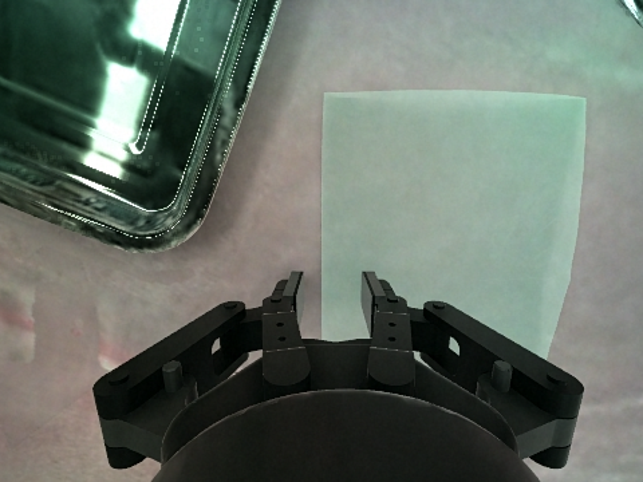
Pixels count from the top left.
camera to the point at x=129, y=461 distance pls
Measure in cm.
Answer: 8.6
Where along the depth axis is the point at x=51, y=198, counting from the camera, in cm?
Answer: 16.6
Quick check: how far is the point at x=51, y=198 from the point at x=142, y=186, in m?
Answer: 0.043
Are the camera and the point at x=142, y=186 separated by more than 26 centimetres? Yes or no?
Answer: No
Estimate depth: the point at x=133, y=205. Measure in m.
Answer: 0.180
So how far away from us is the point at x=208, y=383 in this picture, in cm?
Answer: 11.1
